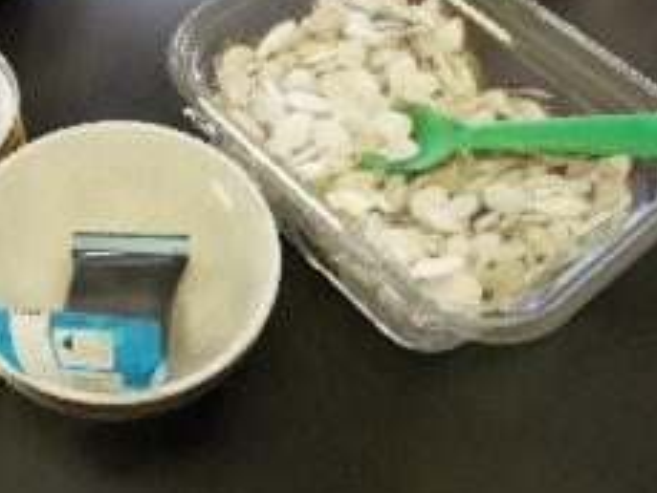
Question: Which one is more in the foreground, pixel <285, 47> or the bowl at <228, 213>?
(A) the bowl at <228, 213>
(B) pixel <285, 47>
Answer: (A)

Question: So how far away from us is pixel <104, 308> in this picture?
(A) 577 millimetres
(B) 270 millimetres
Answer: (B)

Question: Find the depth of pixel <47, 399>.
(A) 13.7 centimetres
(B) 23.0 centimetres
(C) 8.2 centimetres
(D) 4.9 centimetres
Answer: (B)

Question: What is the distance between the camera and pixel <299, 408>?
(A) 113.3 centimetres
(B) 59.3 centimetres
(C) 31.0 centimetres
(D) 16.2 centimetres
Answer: (C)

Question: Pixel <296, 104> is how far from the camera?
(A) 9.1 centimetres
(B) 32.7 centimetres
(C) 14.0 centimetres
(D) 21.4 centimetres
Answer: (B)

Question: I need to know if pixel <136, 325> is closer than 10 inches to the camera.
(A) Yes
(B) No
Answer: (A)

